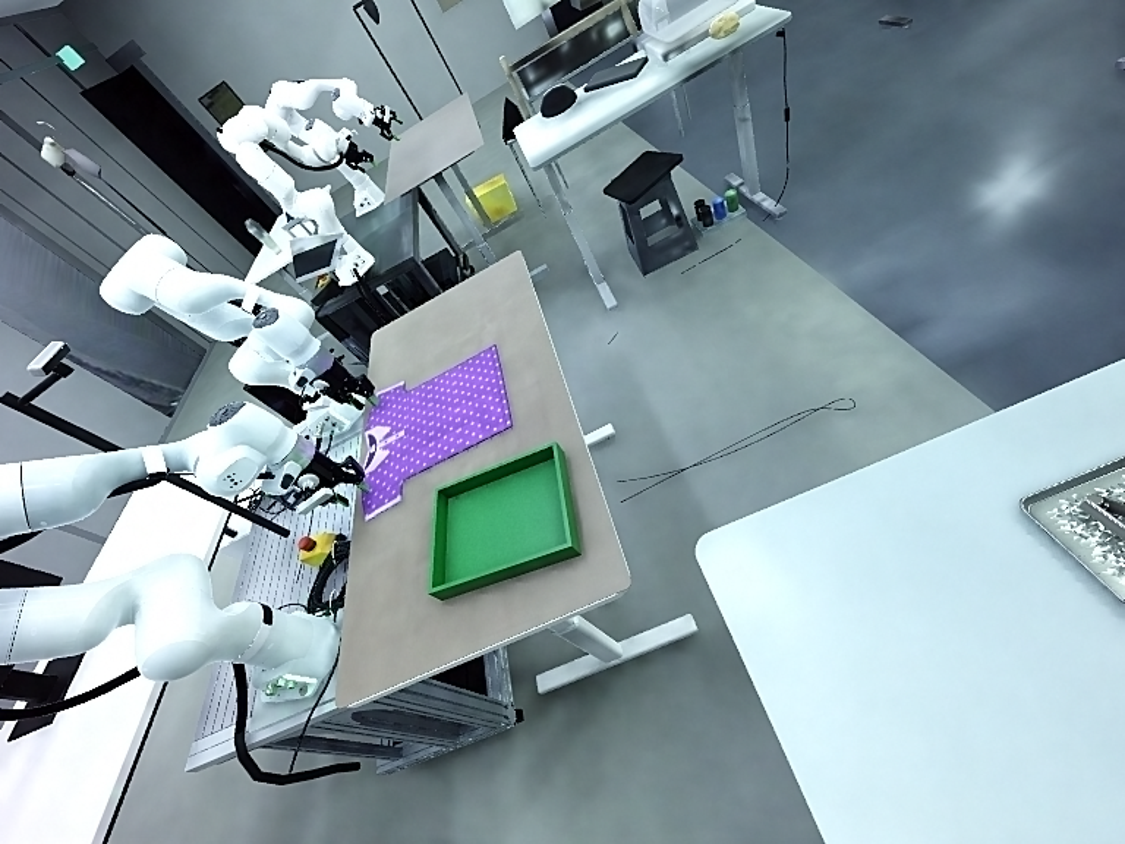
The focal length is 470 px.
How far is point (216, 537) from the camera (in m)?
1.394
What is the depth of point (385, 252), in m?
2.461
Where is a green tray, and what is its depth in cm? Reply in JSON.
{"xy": [482, 531], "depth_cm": 94.2}
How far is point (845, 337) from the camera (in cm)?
186.5
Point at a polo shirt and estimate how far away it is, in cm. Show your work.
Pixel: (409, 430)
Opposite edges: (365, 463), (502, 370)
Span in pixels = √((502 − 365)² + (463 − 370)²) = 166 px
Actual span ≈ 43.6 cm
Depth = focal length × actual span ÷ span in pixels = 470 × 43.6 ÷ 166 = 123.4 cm
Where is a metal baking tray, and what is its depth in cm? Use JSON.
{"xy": [1072, 539], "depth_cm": 56.1}
